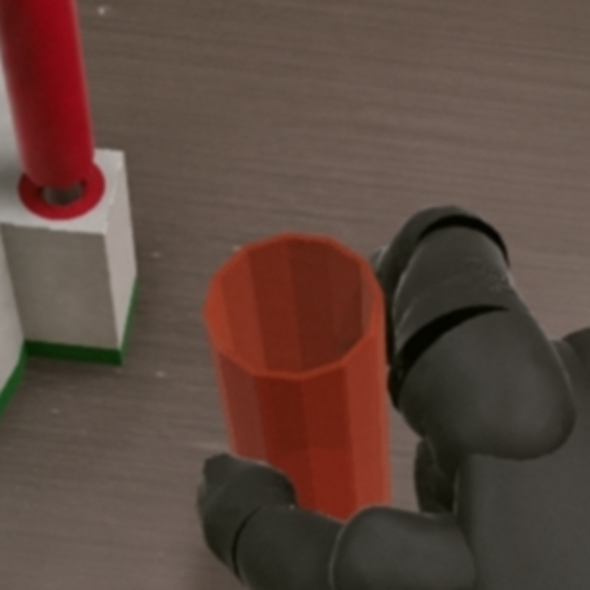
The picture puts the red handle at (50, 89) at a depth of 40 centimeters.
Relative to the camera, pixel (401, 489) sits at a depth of 46 centimeters.
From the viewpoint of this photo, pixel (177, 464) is 47 centimeters away.
